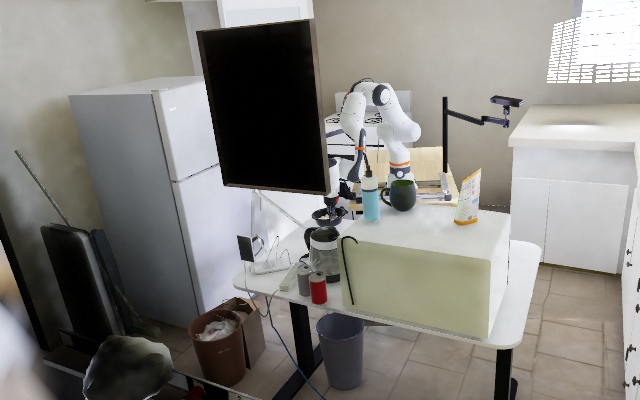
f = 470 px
**Question:** For the large box located at (427, 285) and the desk lamp located at (256, 268), whose distance to the camera is larger? Reply in plain English.
**Answer:** Checking the large box located at (427, 285) against the desk lamp located at (256, 268), the farther from the camera turns out to be the desk lamp.

**Question:** Quick sanity check: the red soda can located at (318, 289) more than 2.3 m out from the camera?
**Answer:** nope

**Question:** How far is the bin located at (335, 342) located from the desk lamp located at (256, 268)? Reply in plain English.
**Answer:** The distance from the bin located at (335, 342) to the desk lamp located at (256, 268) is 0.55 m.

**Question:** Which of the white power strip located at (290, 281) and the bin located at (335, 342) is the camera farther from? Reply in plain English.
**Answer:** In terms of distance to the camera, between the white power strip located at (290, 281) and the bin located at (335, 342) the larger belongs to the bin.

